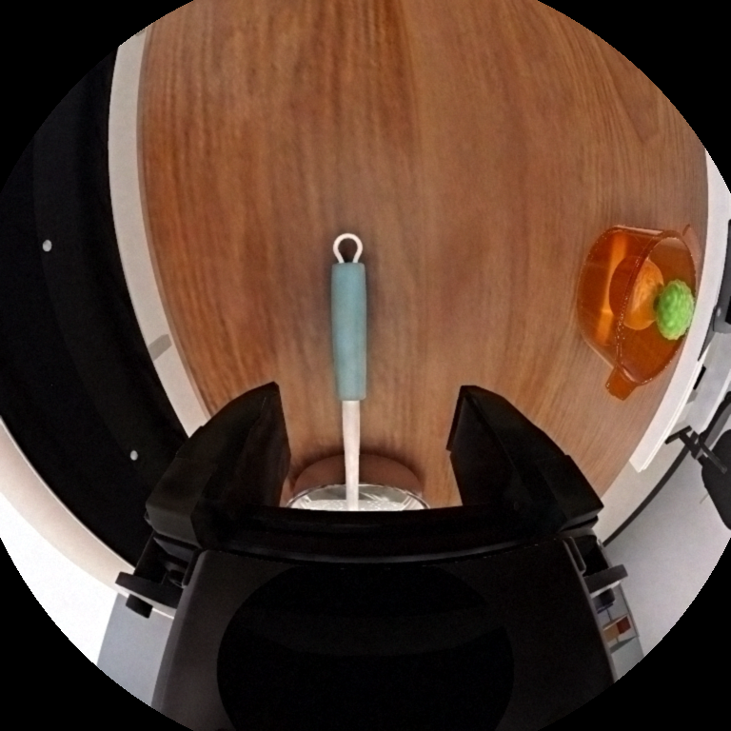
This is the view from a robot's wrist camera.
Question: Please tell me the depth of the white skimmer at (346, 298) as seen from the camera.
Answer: about 10.3 cm

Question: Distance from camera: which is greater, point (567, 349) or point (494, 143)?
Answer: point (567, 349)

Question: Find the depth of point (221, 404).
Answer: about 14.4 cm

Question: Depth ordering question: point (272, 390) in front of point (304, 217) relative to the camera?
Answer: yep

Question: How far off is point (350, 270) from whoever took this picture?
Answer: about 10.0 cm

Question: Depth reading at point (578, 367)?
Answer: about 13.7 cm

